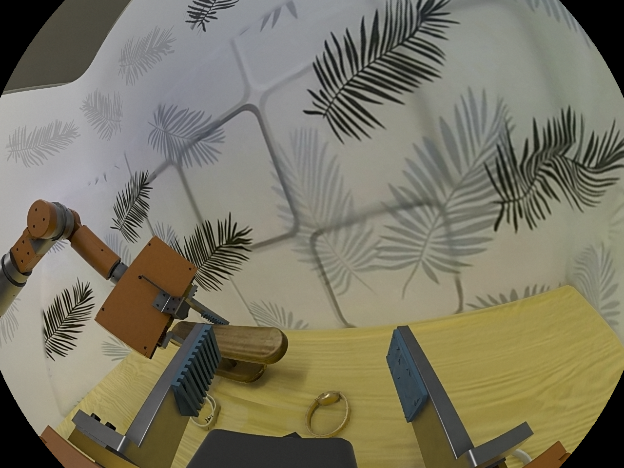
Operator: When you look at this photo, can you tell me which of the two, pixel 126,268 or pixel 305,361, is positioned farther away from the camera that took it?
Robot: Pixel 305,361
Operator: How far is the gold watch @ 330,395 from where the picture was taken, in centimeters? Round it.
Robot: 23 centimeters
Operator: Depth check: which is nearer the camera, pixel 428,342 or pixel 398,441?
Robot: Pixel 398,441
Operator: What's farther from the viewpoint: pixel 471,393 or pixel 357,374?
Robot: Pixel 357,374
Operator: how far between pixel 428,342 and the gold watch @ 330,395
Report lengths in centimeters. Round it.
Robot: 15 centimeters
Operator: Could you tell me how far apart pixel 126,268 and pixel 471,393 really are, in centimeters? Round it.
Robot: 46 centimeters
Operator: I'm wondering how far pixel 357,374 is from pixel 398,441. Report lengths in centimeters. Round it.
Robot: 12 centimeters
